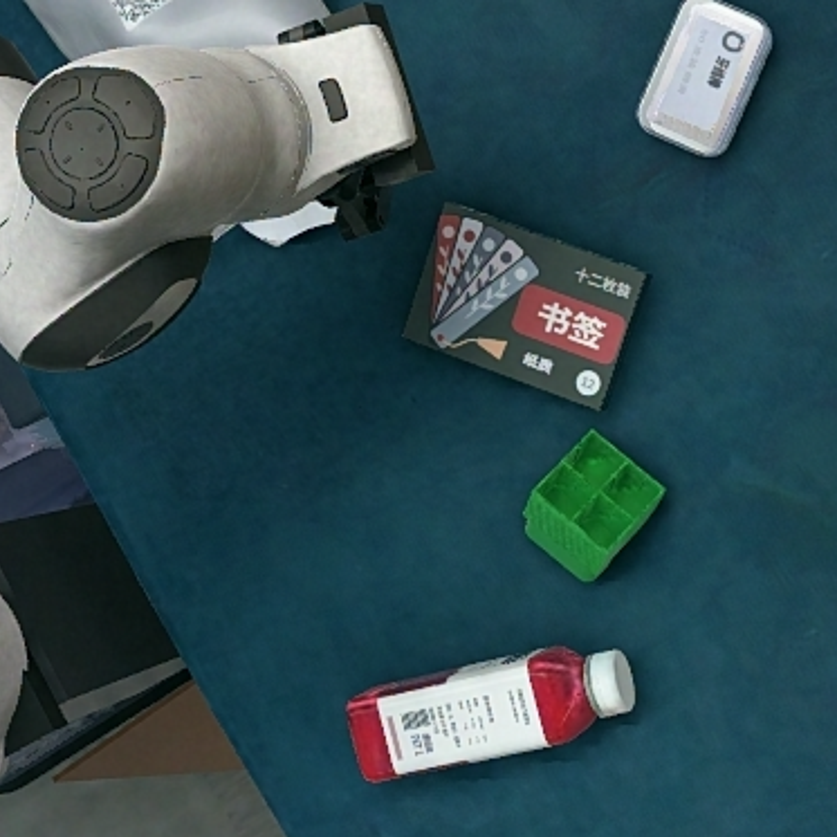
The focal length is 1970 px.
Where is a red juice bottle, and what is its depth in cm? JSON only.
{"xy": [510, 703], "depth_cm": 126.0}
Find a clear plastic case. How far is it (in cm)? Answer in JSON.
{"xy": [698, 86], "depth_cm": 121.8}
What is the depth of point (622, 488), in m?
1.285
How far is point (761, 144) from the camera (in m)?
1.245
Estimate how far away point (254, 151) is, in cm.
93.7
